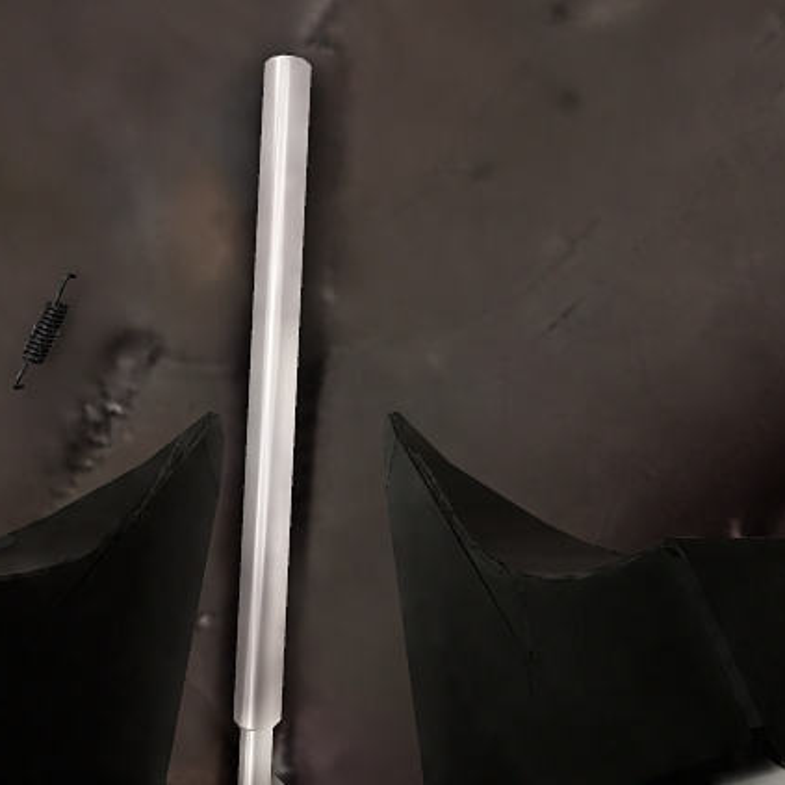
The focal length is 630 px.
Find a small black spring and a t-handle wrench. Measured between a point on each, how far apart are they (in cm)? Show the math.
Small black spring: at (34, 347), depth ≈ 20.1 cm
T-handle wrench: at (253, 761), depth ≈ 18.7 cm
Offset across the image ≈ 14.3 cm
Depth offset = 20.1 − 18.7 = 1.4 cm
Distance = √(offset across the image² + depth offset²) = √(14.3² + 1.4²) = 14.4 cm
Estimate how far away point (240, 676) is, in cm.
18.8
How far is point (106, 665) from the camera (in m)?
0.078
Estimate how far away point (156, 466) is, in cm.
10.6
